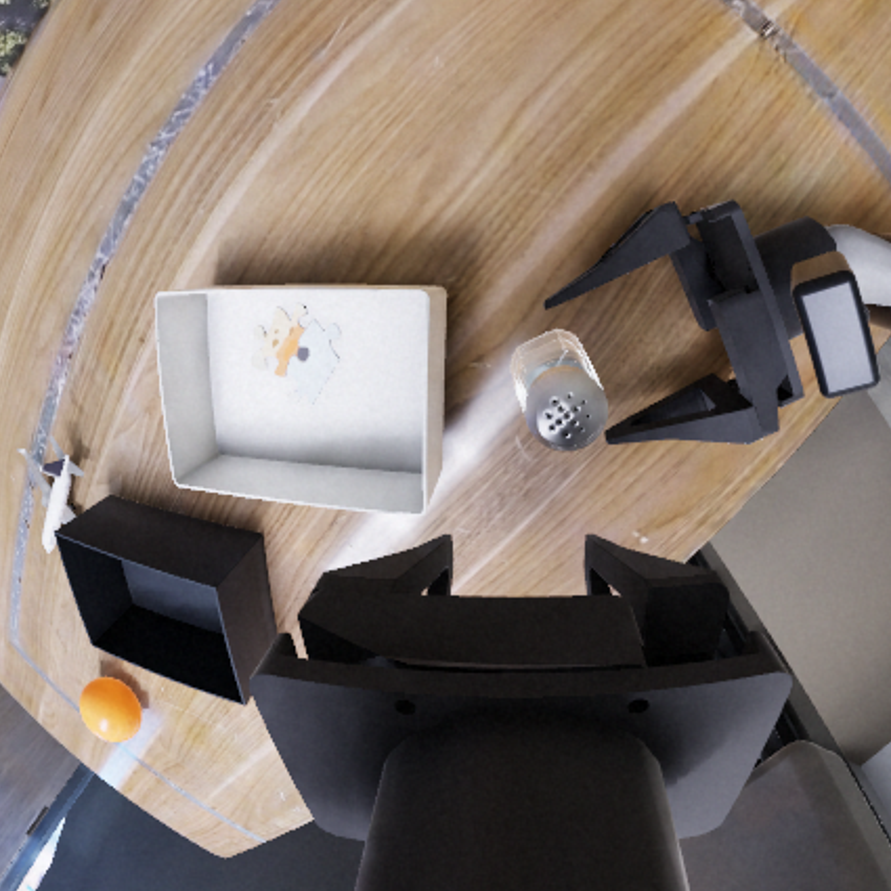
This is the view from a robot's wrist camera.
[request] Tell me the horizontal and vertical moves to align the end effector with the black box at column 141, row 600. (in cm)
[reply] left 34.0; down 16.4
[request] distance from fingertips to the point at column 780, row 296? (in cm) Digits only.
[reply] 16.2
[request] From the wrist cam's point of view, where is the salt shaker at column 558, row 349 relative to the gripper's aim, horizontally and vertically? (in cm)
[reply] right 1.9; up 6.2
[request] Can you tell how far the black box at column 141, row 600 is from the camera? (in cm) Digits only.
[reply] 34.4
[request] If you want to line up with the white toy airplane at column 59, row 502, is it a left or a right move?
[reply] left
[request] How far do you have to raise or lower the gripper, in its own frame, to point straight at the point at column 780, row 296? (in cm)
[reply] up 9.2
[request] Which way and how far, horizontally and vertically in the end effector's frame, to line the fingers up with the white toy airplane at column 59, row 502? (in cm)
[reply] left 39.8; down 6.5
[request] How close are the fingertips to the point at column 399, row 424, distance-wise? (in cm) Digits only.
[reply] 14.6
